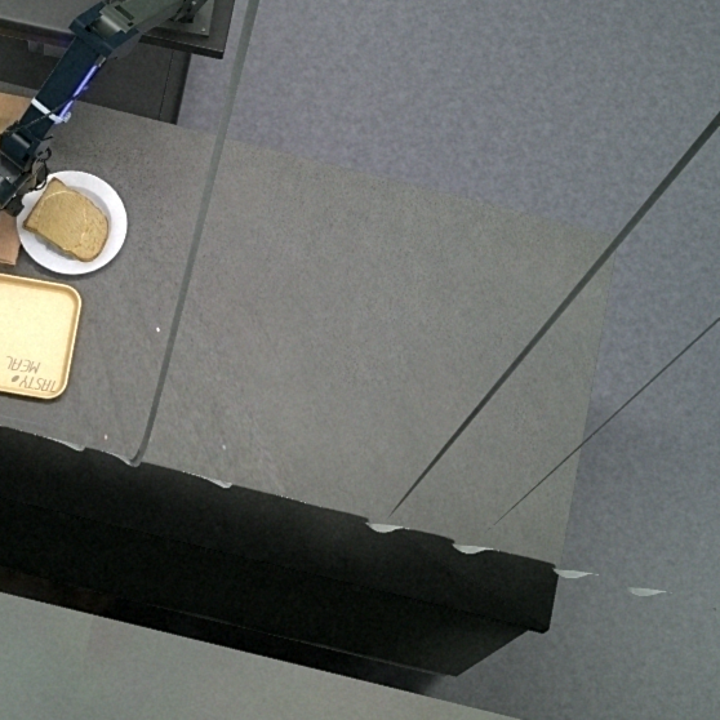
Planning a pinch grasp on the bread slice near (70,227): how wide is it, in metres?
0.15m

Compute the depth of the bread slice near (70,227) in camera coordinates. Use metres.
3.65m

